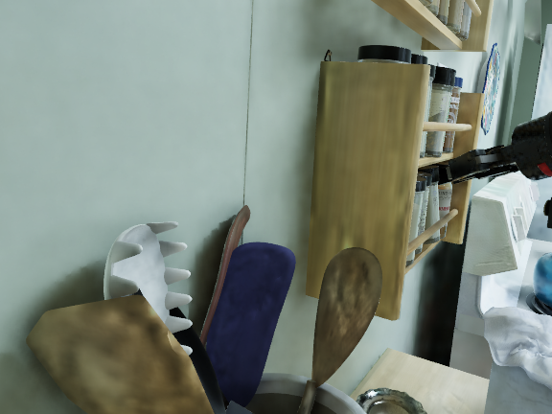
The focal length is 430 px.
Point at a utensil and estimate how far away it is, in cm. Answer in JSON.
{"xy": [141, 242], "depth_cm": 22.5}
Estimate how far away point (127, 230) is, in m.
0.206
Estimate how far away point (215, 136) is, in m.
0.286
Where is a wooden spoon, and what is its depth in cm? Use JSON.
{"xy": [347, 277], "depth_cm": 32.2}
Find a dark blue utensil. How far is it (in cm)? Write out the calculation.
Location: (244, 356)
Edges: (224, 393), (268, 243)
Apparent span = √((268 - 224)² + (393 - 243)²) = 156 px
True span ≈ 11.0 cm
Distance = focal length · true span / apparent span = 430 · 11.0 / 156 = 30.3 cm
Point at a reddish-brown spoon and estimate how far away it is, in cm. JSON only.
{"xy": [236, 227], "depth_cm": 30.6}
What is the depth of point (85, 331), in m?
0.183
